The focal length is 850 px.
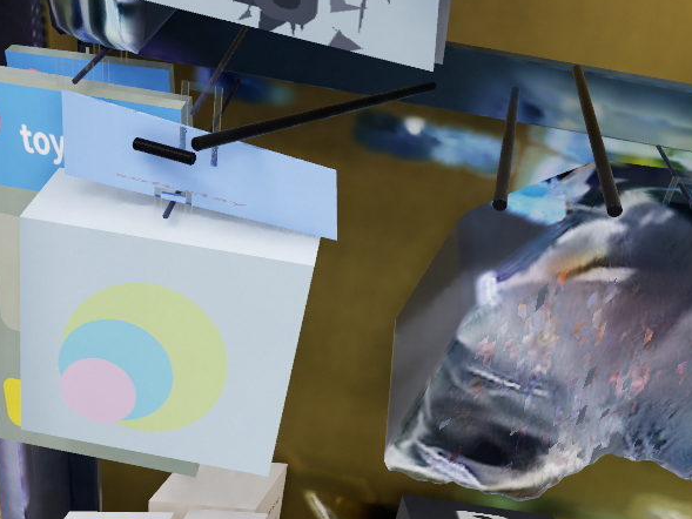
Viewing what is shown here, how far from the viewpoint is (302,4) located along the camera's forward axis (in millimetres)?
367

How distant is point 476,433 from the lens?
500 millimetres

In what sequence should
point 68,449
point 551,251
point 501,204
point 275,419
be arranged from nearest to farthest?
point 501,204, point 275,419, point 551,251, point 68,449

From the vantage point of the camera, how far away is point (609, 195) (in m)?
0.343

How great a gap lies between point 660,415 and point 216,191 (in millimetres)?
319

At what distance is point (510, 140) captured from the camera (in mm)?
426

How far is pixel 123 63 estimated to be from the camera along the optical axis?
0.468 metres

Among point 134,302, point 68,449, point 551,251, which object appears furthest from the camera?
point 68,449

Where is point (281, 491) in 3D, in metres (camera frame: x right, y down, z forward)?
(-0.060, 0.217, 0.796)

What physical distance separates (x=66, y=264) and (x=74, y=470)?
475 millimetres

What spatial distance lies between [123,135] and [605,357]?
0.304 metres

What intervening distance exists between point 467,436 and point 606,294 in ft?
0.385

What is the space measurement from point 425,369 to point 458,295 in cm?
4.9

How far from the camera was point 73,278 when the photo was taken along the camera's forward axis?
16.17 inches

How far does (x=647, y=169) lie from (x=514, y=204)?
0.280ft

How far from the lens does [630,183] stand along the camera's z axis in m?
0.511

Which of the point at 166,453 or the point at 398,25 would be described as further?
the point at 166,453

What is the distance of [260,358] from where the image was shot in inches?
16.82

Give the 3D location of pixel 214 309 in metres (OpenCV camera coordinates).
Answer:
(-0.064, 0.024, 0.413)

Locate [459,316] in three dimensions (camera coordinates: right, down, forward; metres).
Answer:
(0.066, 0.033, 0.491)

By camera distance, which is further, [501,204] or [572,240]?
[572,240]

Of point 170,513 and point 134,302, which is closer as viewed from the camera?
point 134,302

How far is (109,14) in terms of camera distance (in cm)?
41.0
